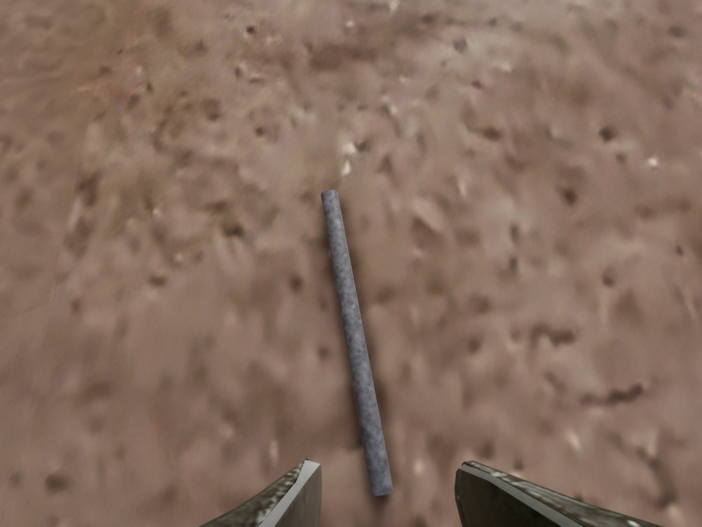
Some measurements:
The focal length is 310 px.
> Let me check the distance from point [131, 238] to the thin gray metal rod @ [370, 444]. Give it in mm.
172
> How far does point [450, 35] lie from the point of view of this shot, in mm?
229
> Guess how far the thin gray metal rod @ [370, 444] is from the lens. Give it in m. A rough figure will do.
0.14
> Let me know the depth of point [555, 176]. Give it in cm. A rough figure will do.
19
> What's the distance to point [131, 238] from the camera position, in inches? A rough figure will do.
7
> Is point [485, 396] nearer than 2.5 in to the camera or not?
No
